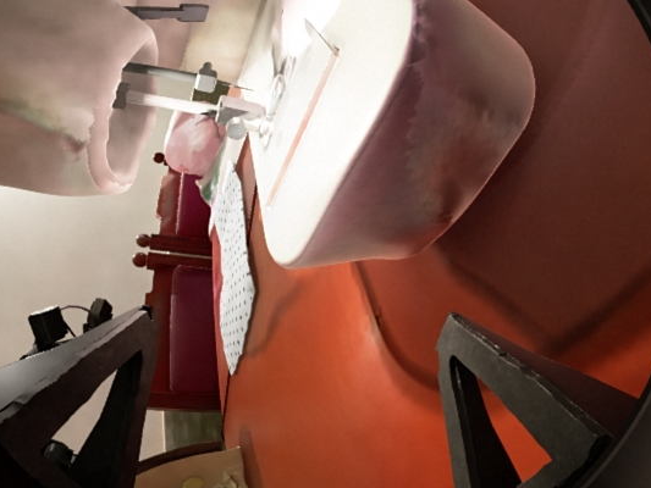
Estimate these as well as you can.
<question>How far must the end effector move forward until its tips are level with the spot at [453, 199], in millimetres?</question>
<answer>Approx. 40 mm.</answer>
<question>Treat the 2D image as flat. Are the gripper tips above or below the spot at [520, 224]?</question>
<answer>Below.</answer>
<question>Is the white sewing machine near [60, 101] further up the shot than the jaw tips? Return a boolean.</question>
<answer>True.</answer>
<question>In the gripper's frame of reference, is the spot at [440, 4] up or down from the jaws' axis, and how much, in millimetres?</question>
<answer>91 mm up.</answer>
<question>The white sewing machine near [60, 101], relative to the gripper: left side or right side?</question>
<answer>Left.</answer>
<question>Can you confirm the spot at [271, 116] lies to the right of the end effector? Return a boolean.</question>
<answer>False</answer>
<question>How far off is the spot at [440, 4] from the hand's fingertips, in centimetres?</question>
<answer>Approx. 10.1 cm.</answer>
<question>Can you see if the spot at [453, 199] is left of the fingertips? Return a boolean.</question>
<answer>False</answer>
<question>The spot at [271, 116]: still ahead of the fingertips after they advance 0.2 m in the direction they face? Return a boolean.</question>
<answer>False</answer>
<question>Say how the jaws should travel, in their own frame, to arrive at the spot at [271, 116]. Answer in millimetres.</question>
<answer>14 mm left / 45 mm up / 98 mm forward.</answer>
